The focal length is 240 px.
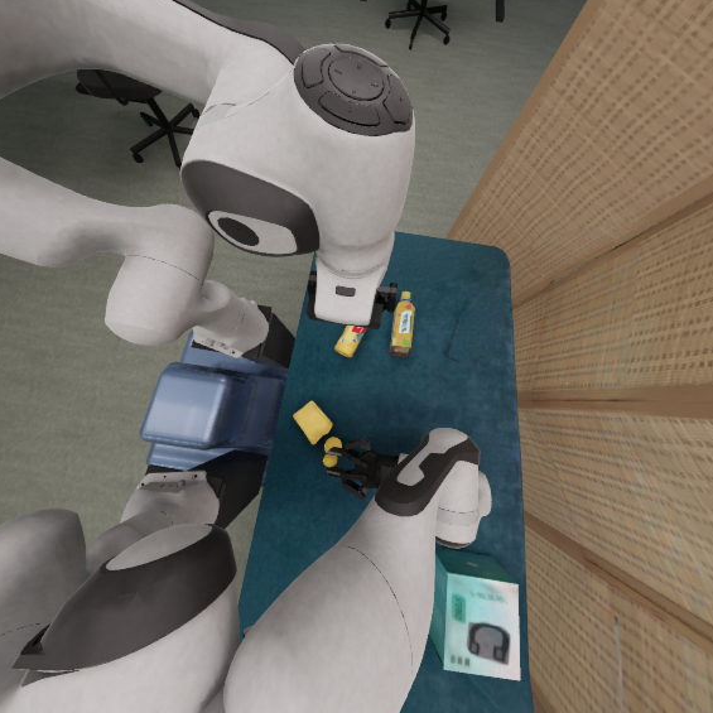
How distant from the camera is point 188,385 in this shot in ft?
2.226

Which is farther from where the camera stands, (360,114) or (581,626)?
(581,626)

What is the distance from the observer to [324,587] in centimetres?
20.5

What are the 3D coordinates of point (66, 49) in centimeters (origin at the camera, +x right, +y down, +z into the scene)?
(-21.9, -23.5, 15.7)

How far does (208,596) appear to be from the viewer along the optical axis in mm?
187

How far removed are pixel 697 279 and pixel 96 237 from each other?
1059 millimetres

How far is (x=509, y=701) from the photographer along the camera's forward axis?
62.6cm

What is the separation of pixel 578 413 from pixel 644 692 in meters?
0.647

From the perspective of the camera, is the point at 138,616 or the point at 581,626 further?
the point at 581,626

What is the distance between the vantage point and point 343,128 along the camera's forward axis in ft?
0.377

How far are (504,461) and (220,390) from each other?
836 mm

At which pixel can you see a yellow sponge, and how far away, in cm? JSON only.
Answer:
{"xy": [311, 413], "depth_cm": 68.2}

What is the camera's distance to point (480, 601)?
567mm

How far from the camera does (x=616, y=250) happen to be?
0.662 m

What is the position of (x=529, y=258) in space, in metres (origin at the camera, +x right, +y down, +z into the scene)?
(0.701, -0.422, 0.916)

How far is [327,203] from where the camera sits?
0.516ft

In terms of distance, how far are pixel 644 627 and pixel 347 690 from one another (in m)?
0.966

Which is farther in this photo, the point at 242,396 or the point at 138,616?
the point at 242,396

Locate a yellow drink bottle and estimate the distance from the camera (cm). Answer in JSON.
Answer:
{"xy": [396, 343], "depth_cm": 69.1}
